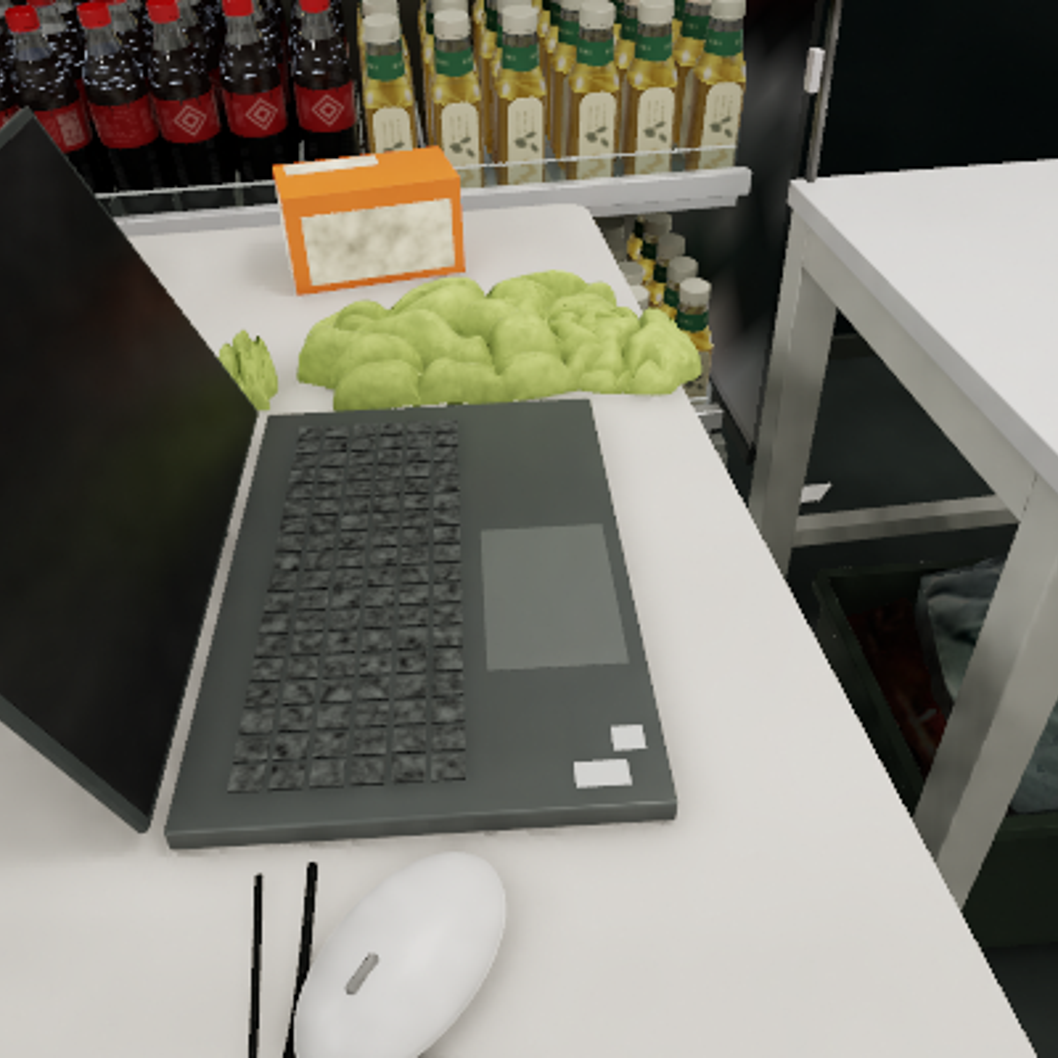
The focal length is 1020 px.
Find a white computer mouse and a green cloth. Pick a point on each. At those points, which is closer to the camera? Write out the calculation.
White computer mouse: pixel (429, 961), depth ≈ 38.5 cm
Green cloth: pixel (456, 321), depth ≈ 78.3 cm
Depths: 38.5 < 78.3
Answer: white computer mouse
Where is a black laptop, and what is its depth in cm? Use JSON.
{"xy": [59, 509], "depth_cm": 47.7}
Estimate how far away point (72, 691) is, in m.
0.439
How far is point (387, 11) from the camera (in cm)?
108.2
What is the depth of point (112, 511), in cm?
51.5
